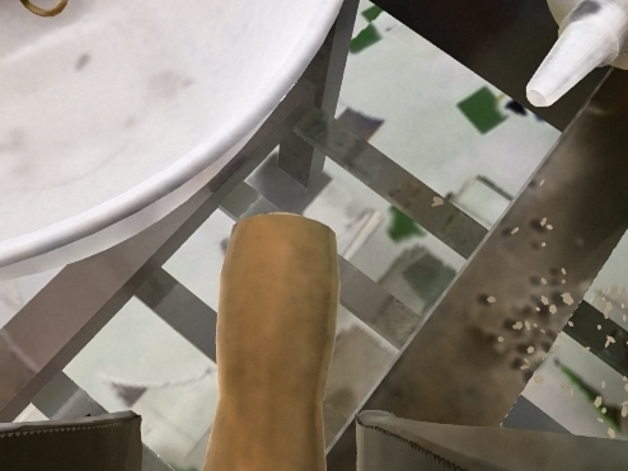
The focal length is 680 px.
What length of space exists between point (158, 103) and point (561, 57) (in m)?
0.079

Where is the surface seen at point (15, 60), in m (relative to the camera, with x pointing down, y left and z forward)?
(-0.036, 0.062, 0.142)

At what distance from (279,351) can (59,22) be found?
0.287 ft

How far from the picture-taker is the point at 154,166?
12.7 cm

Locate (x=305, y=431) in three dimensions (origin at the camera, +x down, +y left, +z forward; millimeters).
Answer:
(31, 1, 110)

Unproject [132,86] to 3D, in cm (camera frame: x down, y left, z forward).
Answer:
(-3.1, 3.7, 14.1)

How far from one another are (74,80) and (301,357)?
0.076 m

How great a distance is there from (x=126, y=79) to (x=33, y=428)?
3.76 inches

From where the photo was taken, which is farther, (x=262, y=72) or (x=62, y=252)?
(x=262, y=72)

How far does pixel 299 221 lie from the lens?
12.1 cm

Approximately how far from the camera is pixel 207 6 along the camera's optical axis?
137 millimetres

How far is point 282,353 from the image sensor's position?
0.112m

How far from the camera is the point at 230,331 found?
0.116 meters

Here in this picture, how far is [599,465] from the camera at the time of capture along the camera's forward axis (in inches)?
1.20

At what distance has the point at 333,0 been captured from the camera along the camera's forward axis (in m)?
0.086

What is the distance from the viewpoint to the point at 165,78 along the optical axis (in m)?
0.140

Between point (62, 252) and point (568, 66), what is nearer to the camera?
point (62, 252)

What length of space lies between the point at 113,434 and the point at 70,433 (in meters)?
0.012

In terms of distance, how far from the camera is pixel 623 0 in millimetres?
132

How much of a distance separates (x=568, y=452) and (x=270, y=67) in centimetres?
8.1
